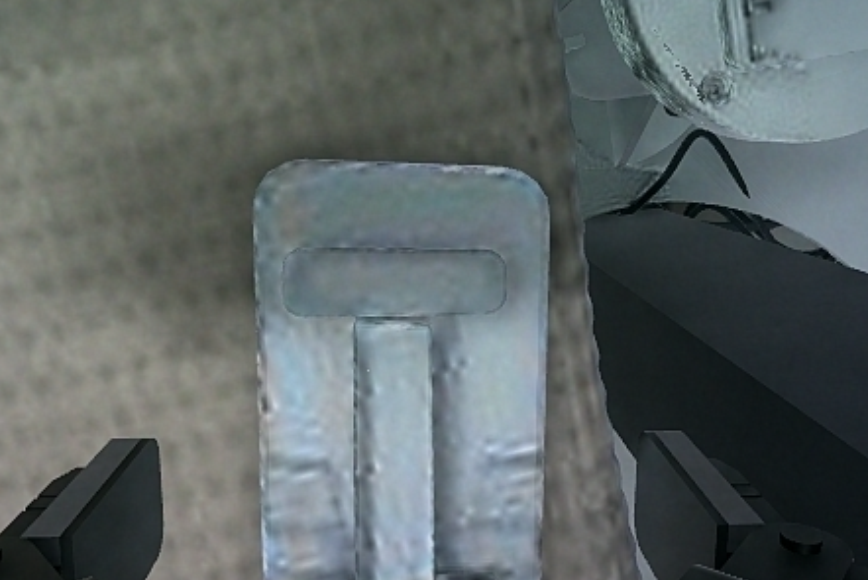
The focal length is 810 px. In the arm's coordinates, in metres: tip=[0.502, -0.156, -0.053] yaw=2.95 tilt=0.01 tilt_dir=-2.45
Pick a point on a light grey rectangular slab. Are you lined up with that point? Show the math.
Light grey rectangular slab: pixel (431, 337)
Spot straight below the gripper: (401, 412)
Gap right in the image ≈ 0.006 m
Gap up in the image ≈ 0.017 m
Image right, in the arm's axes = (cos(yaw), sin(yaw)) = (cos(2.95), sin(2.95)) = (-0.982, 0.190)
Image up, in the arm's axes = (-sin(yaw), cos(yaw)) = (-0.190, -0.982)
Move = gap right × image right + gap up × image up = 0.006 × (-0.982, 0.190) + 0.017 × (-0.190, -0.982) = (-0.009, -0.016) m
Goal = tip + move = (0.502, -0.156) + (-0.009, -0.016) = (0.493, -0.172) m
Distance to move = √((-0.009)² + (-0.016)²) = 0.018 m
Lined up (within 0.02 m)? 0.018 < 0.02, so yes
